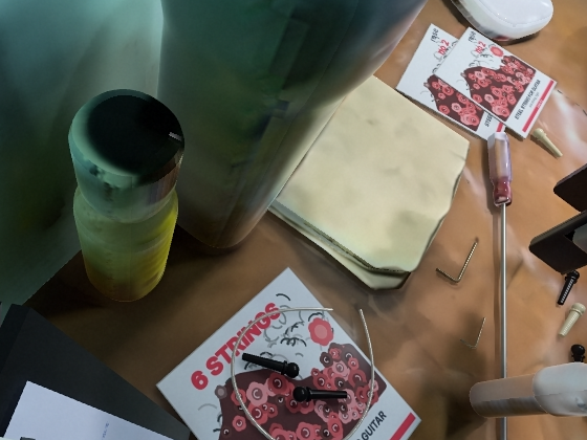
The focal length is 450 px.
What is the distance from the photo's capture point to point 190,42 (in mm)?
129

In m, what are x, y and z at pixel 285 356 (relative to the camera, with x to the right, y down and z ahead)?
(-0.005, 0.071, 0.231)

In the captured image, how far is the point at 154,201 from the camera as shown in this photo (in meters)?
0.14

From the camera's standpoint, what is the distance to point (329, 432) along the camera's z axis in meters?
0.22

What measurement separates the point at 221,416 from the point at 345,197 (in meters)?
0.14

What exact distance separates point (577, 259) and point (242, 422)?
0.17 metres

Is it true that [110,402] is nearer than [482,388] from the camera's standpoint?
Yes

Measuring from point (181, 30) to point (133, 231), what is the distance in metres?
0.07

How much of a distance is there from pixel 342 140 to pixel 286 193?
61 millimetres

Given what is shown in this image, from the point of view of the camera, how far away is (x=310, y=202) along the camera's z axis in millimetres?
270

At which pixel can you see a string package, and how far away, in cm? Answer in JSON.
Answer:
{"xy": [490, 63], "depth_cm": 40.2}

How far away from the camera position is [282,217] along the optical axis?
0.27m

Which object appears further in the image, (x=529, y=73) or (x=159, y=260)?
(x=529, y=73)

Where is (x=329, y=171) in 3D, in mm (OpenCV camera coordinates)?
(22, -31, 286)

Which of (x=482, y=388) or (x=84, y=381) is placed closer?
(x=84, y=381)

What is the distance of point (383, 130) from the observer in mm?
317

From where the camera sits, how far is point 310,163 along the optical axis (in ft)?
0.93

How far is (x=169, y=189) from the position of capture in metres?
0.14
